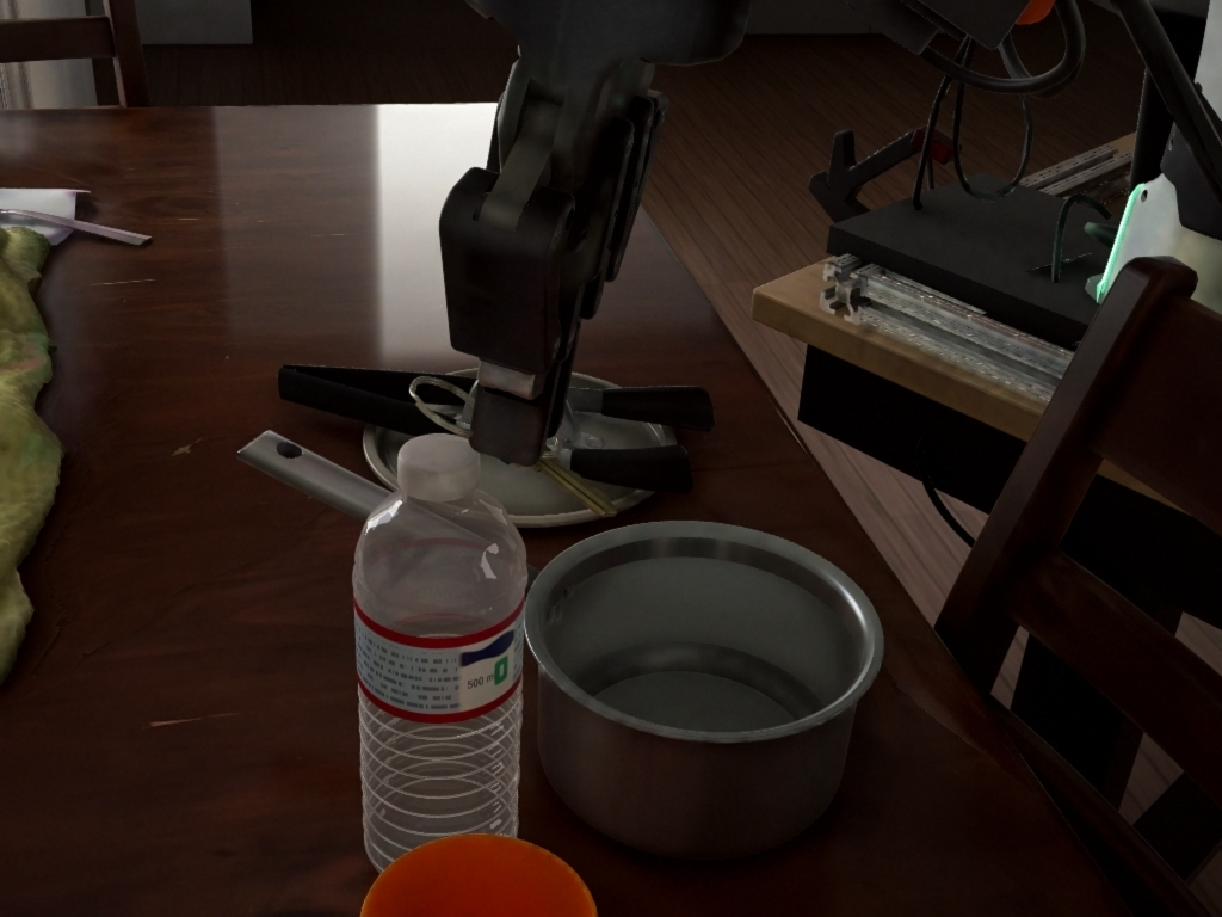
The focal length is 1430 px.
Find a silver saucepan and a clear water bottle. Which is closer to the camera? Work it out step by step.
Silver saucepan: pixel (734, 639), depth ≈ 70.5 cm
Clear water bottle: pixel (444, 664), depth ≈ 51.0 cm
Depths: 51.0 < 70.5
Closer to the camera: clear water bottle
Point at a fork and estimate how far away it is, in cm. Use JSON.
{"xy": [107, 231], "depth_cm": 113.2}
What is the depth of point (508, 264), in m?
0.34
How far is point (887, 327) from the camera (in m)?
1.03
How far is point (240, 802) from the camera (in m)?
0.62
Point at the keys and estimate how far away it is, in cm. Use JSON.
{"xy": [578, 485], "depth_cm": 43.3}
